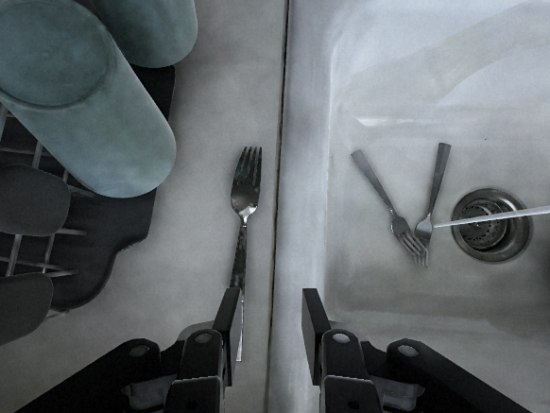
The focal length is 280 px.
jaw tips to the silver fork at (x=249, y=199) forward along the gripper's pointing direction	12.3 cm
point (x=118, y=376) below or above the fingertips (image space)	below
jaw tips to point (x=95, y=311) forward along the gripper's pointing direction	12.2 cm
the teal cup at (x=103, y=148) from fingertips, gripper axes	9.4 cm to the left, 7.7 cm up, 3.7 cm forward
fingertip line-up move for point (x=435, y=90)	23.4 cm to the right, 17.3 cm up
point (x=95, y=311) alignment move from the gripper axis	16.6 cm to the left, 6.9 cm down
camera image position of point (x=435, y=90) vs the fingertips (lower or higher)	higher
